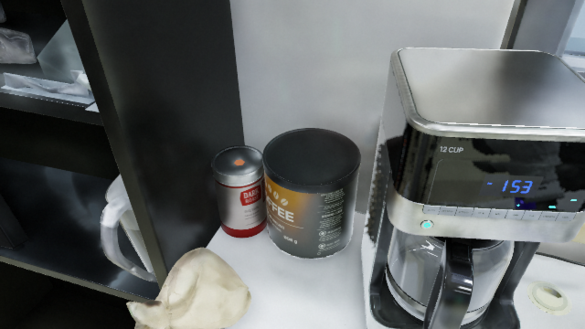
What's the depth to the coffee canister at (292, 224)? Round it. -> 26 inches.
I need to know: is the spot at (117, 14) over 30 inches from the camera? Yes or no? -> No.
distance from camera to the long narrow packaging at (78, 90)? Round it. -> 20 inches.
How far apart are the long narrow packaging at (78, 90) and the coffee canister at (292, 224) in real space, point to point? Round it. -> 14 inches.
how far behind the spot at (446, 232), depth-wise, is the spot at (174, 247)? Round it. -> 9 inches.
